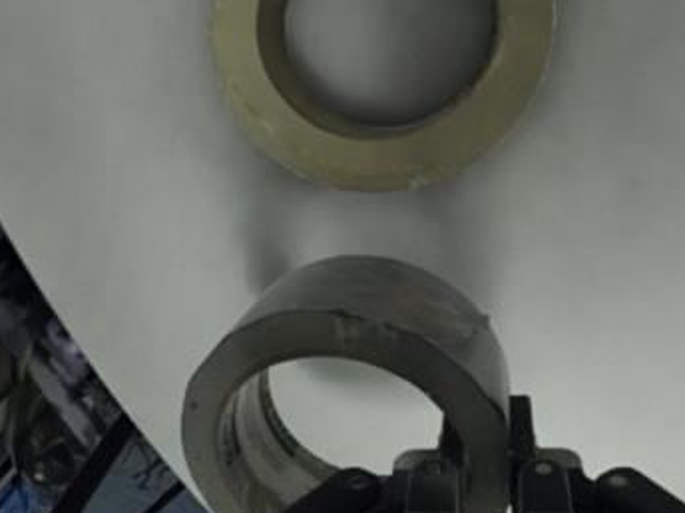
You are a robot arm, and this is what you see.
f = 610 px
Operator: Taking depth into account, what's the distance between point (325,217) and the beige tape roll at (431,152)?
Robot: 59 millimeters
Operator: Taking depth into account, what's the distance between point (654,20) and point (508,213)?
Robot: 92 millimeters
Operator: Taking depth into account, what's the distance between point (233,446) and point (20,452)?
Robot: 727 millimeters
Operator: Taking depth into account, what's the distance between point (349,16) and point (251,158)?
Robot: 66 millimeters
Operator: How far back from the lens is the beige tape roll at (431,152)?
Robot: 199 millimeters
